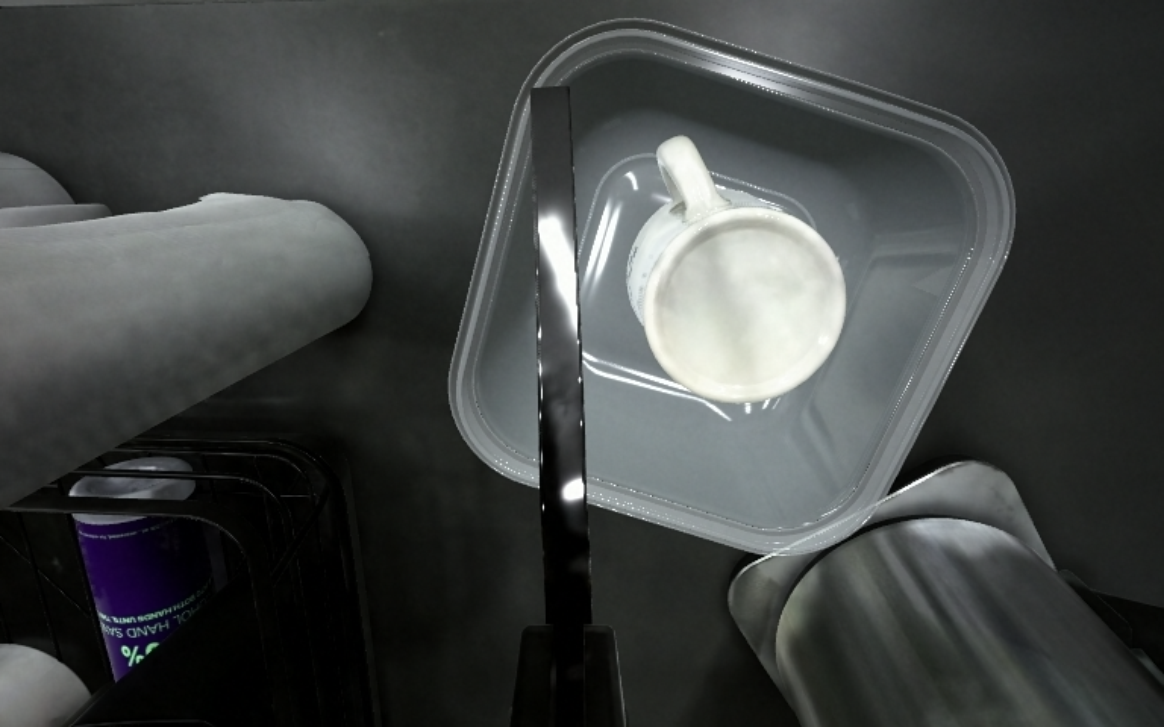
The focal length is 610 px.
Checking: how far is the glossy black utensil from my camera right now? [meters]
~0.128 meters

Checking: how far is the white cup located at [773, 291] from my camera right now? [meters]
~0.222 meters

Checking: how far is the black rack located at [219, 520] from my camera right now? [meters]
~0.223 meters

Does the white cup located at [773, 291] measure wider than 0.1 meters across? Answer yes or no.
no

What distance separates the white cup located at [773, 291] from the black rack located at [219, 520]? [meters]
~0.218 meters

